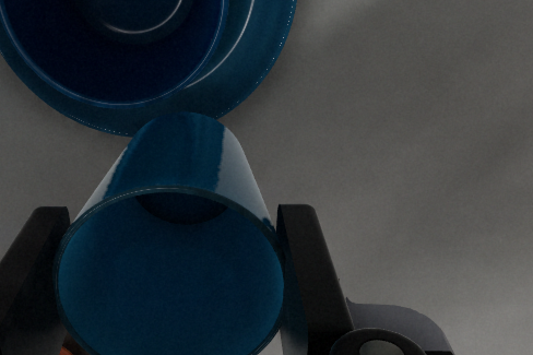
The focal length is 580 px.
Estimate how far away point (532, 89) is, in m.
0.20
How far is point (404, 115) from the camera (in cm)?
20.2
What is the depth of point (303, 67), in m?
0.20
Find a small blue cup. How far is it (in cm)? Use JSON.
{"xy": [160, 314], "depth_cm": 12.2}
